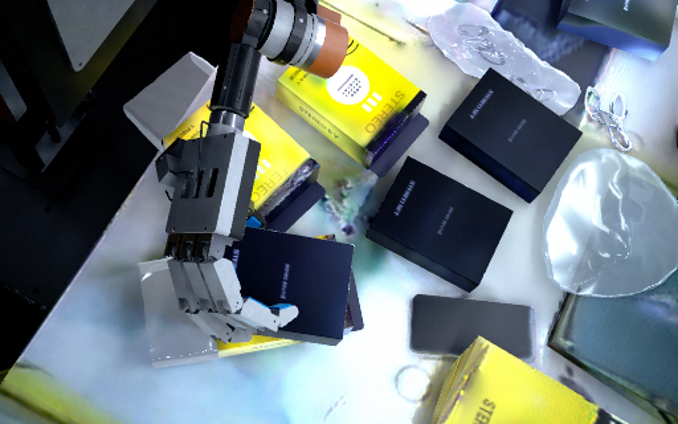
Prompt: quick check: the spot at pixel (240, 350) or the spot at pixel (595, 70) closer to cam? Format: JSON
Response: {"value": "spot at pixel (240, 350)"}

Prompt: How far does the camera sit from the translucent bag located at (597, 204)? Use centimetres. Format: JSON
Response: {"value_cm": 114.9}

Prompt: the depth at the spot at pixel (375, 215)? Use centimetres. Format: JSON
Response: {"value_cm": 117.8}

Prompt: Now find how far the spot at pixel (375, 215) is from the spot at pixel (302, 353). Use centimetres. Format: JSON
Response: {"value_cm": 22.6}

